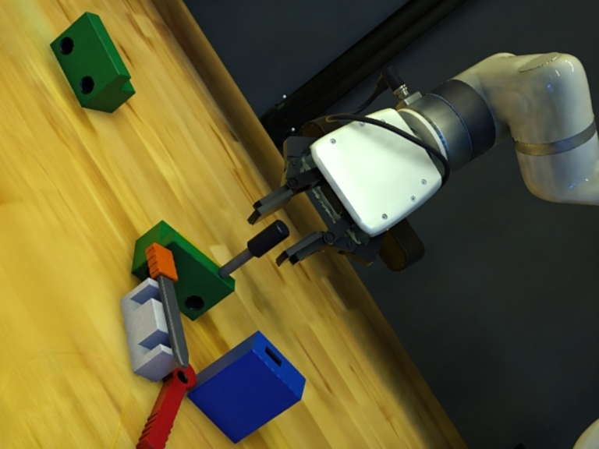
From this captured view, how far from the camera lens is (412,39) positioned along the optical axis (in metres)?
1.598

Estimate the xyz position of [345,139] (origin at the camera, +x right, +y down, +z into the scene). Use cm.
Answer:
(4.1, -7.6, 115.3)

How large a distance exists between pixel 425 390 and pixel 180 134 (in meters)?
0.415

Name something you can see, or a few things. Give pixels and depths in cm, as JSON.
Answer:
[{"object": "pin", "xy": [262, 245], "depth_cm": 111.2}]

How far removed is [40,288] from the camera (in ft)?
3.323

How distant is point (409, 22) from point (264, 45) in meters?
0.218

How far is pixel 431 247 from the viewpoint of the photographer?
1.630 m

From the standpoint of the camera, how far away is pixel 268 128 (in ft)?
5.520

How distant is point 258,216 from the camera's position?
112.3cm

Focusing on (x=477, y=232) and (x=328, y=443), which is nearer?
(x=328, y=443)

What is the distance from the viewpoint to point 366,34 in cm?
162.5

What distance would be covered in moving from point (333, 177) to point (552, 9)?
542mm

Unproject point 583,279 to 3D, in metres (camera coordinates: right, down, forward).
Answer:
(0.343, 0.067, 1.549)

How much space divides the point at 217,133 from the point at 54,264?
1.450 feet

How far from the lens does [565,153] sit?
3.804 ft

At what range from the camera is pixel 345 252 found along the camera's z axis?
1148 mm

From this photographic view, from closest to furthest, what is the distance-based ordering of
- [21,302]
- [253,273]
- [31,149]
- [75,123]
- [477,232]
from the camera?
1. [21,302]
2. [31,149]
3. [75,123]
4. [253,273]
5. [477,232]

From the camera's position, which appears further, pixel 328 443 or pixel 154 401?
pixel 328 443
